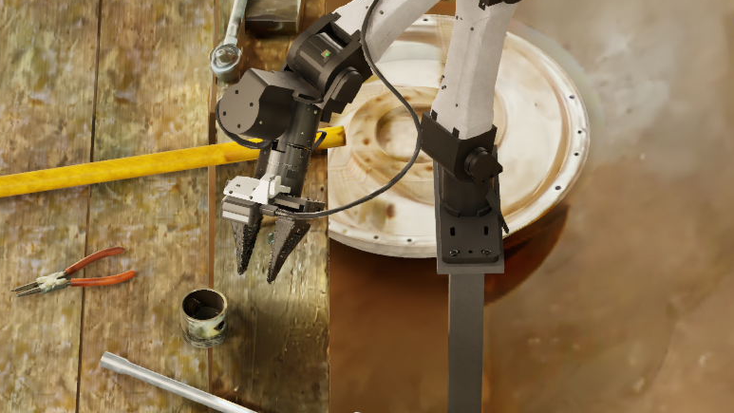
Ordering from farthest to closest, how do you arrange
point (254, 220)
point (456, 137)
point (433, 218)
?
point (433, 218), point (456, 137), point (254, 220)

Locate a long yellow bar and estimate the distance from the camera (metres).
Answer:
(6, 190), 4.462 metres

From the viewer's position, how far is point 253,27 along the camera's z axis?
467.2cm

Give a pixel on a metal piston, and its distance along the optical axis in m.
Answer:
[197, 319], 4.321 m

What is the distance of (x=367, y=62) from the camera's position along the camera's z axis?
4.099m

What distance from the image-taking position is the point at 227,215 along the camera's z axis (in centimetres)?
404.7

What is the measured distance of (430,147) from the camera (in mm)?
4358

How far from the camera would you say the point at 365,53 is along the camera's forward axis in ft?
13.361

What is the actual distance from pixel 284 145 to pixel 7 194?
1.638 feet

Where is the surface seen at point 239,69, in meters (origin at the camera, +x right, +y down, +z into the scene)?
(-0.159, -0.171, 4.593)

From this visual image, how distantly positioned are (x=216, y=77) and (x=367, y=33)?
0.555 m

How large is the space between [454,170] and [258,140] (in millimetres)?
292

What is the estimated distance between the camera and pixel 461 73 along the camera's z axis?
168.39 inches

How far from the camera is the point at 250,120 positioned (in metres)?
4.036

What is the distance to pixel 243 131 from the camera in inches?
159.04

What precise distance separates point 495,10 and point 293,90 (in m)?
0.288

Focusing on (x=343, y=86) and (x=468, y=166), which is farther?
(x=468, y=166)

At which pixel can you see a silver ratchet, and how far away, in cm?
(223, 58), 458.5 cm

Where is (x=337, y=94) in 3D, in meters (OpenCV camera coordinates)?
(-0.033, -0.124, 4.072)

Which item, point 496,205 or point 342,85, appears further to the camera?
point 496,205

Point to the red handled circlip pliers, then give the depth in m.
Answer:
[52, 281], 4.363 m
